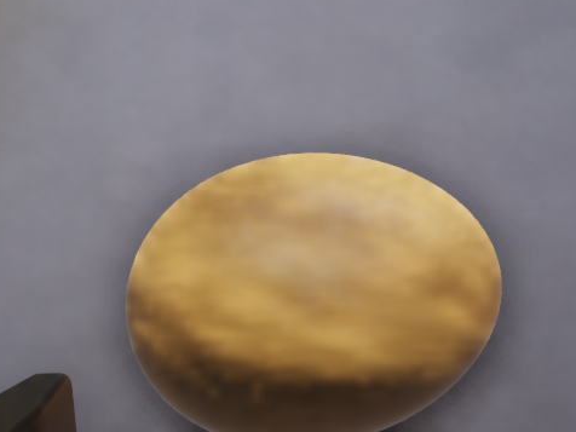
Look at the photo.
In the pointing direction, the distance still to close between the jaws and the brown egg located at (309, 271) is 0.5 inches.
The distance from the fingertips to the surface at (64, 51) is 4.3 inches.
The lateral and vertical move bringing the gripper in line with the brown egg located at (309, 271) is 0.3 inches left and 0.5 inches up.
